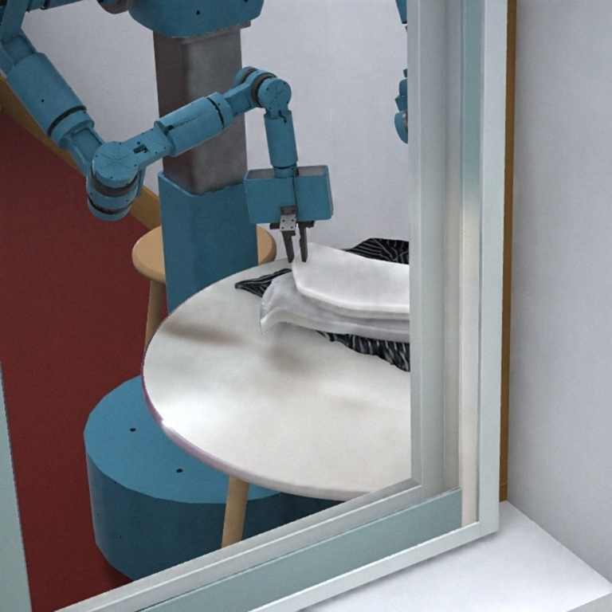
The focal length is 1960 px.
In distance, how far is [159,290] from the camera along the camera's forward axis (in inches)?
169.49

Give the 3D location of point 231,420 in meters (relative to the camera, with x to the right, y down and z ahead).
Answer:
(-0.119, 0.183, 3.140)

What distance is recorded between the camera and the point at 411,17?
234.2 centimetres

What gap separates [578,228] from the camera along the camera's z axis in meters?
2.42

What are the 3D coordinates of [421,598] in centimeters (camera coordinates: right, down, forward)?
(15.1, 38.1, 256.3)

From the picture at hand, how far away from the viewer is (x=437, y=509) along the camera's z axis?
8.493ft

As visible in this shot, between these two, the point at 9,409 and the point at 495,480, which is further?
the point at 9,409

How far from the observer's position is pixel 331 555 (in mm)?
2520

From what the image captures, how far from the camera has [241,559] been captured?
99.64 inches

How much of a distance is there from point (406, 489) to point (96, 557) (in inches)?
62.26

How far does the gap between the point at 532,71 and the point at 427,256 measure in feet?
0.88

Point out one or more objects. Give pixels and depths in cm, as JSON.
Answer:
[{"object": "folded white cloth", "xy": [279, 298], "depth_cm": 335.0}]

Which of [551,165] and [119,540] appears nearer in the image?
[551,165]

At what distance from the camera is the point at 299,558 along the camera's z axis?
2491 mm

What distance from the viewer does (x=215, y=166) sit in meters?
3.64

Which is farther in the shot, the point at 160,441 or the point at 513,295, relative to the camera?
the point at 160,441

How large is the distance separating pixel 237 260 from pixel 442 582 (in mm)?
1282

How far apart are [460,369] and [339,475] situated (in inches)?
20.92
